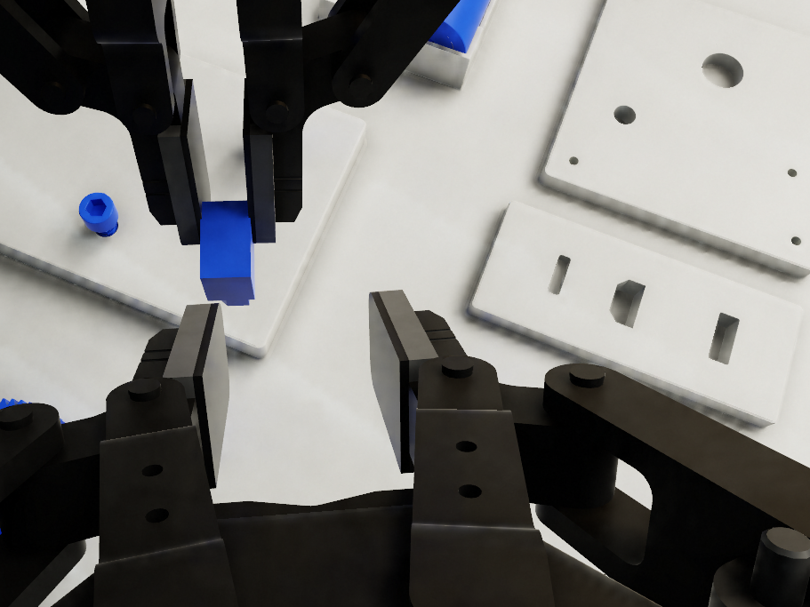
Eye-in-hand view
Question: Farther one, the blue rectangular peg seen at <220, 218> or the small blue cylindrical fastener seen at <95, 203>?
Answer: the small blue cylindrical fastener

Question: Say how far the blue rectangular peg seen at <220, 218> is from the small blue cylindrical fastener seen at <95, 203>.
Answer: 10.9 cm

